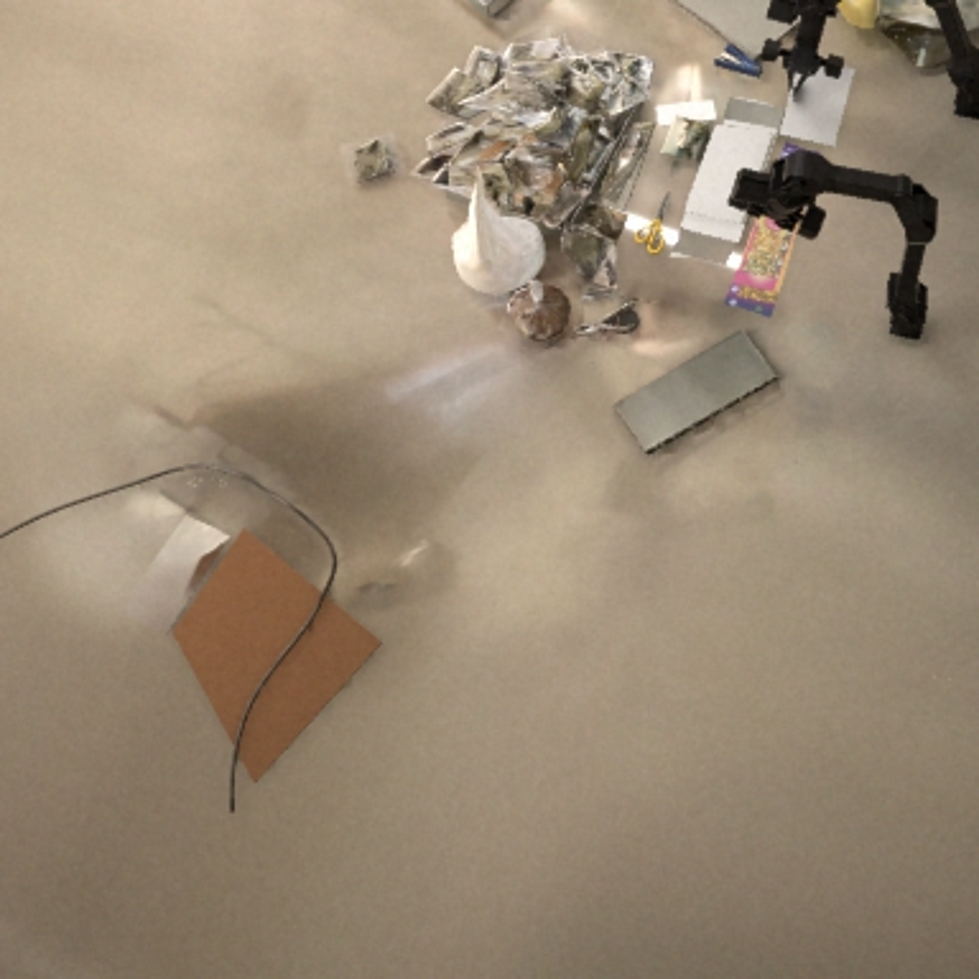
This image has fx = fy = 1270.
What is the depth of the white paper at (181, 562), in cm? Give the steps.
True size ≈ 24.0 cm
Edges: (141, 624), (206, 524)
Size in the image = √((206 - 141)² + (624 - 524)²) = 119 px
Distance = focal length × true size / size in the image = 1270 × 24.0 / 119 = 256.1 cm
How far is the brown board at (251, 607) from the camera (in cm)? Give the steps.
True size ≈ 29.9 cm
Edges: (202, 688), (281, 558)
Size in the image = √((281 - 202)² + (688 - 558)²) = 152 px
Distance = focal length × true size / size in the image = 1270 × 29.9 / 152 = 249.8 cm
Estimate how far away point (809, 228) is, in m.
2.449
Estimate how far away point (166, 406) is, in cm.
280.7
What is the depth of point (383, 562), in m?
2.591
